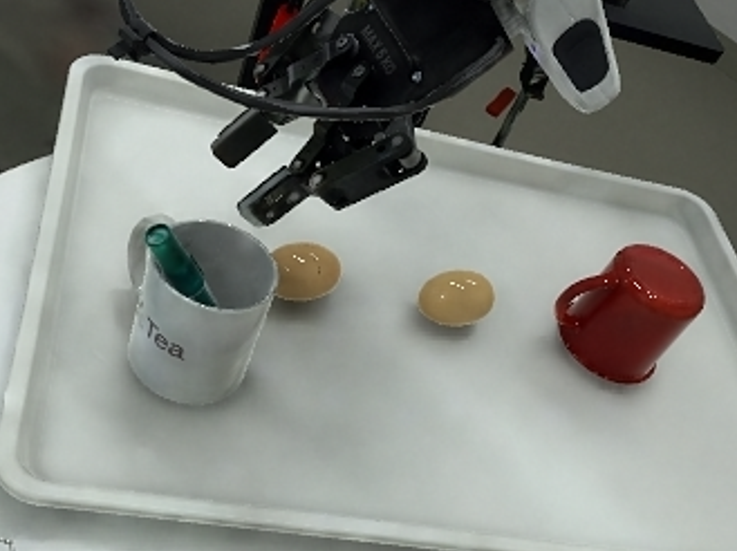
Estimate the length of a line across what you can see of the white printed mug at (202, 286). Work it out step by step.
Actual size ≈ 12.3 cm
Edges: (202, 220), (202, 404)
Size in pixels = 404 − 220 = 184 px
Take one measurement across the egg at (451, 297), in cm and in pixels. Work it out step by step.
Actual size ≈ 6.2 cm
Edges: (416, 297), (495, 297)
Size in pixels = 495 − 416 = 79 px
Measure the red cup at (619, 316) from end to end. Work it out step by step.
Actual size ≈ 11.2 cm
Edges: (582, 364), (669, 253)
Size in pixels = √((669 − 582)² + (364 − 253)²) = 141 px
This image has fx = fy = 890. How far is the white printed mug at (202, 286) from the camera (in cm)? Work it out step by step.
Depth = focal length × actual size / size in pixels = 890 × 12.3 / 184 = 59.5 cm
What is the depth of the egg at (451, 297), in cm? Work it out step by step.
Depth = focal length × actual size / size in pixels = 890 × 6.2 / 79 = 69.8 cm
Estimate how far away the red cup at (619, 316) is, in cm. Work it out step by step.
Depth = focal length × actual size / size in pixels = 890 × 11.2 / 141 = 70.7 cm
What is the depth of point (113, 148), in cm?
74.0
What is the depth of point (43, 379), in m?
0.57
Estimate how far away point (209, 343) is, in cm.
55.1
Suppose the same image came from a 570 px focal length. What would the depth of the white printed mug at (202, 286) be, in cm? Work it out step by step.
Depth = focal length × actual size / size in pixels = 570 × 12.3 / 184 = 38.1 cm
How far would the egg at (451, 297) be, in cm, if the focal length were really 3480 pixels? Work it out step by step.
Depth = focal length × actual size / size in pixels = 3480 × 6.2 / 79 = 273.1 cm
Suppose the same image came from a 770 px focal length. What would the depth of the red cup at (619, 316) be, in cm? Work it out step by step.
Depth = focal length × actual size / size in pixels = 770 × 11.2 / 141 = 61.2 cm
